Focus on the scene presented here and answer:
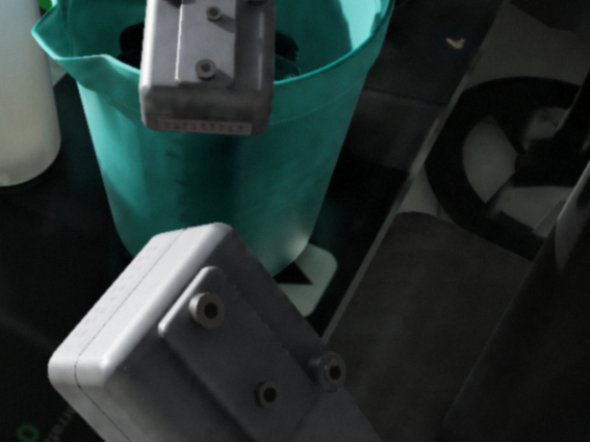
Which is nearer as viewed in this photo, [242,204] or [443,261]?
[242,204]

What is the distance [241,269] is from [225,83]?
0.110m

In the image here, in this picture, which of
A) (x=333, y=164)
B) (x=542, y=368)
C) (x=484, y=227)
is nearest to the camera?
(x=333, y=164)

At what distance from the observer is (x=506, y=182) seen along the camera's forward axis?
4.566 feet

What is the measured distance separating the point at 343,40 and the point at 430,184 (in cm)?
96.2

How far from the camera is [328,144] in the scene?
413mm

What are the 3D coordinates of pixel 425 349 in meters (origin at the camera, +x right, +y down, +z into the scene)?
(0.136, 0.135, 0.940)

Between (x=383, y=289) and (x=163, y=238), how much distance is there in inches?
31.82

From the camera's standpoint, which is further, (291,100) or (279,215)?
(279,215)

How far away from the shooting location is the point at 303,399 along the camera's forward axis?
0.586 feet

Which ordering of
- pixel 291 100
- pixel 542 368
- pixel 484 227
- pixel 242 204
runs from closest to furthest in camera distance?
pixel 291 100
pixel 242 204
pixel 542 368
pixel 484 227

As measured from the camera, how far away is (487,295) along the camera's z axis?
38.92 inches

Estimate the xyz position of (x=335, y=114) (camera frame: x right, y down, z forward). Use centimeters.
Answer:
(1.8, -4.7, 39.4)

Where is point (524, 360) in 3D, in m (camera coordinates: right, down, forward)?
(0.169, 0.103, 0.669)

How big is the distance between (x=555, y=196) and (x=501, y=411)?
0.719m

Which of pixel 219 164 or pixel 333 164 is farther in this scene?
pixel 333 164

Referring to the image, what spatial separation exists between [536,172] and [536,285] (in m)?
0.803

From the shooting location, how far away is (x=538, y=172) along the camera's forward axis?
1.401m

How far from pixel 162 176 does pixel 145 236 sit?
0.069m

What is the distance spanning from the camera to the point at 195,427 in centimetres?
16.3

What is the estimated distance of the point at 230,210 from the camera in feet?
1.376

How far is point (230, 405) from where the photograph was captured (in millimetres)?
166

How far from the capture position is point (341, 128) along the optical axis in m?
0.417
